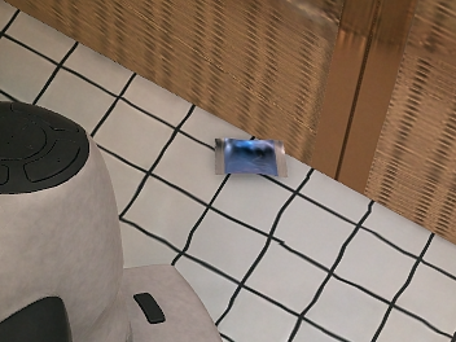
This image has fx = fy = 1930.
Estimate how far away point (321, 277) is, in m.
1.300
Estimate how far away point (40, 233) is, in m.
0.822
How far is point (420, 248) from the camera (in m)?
1.311
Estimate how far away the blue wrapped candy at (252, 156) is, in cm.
134.3
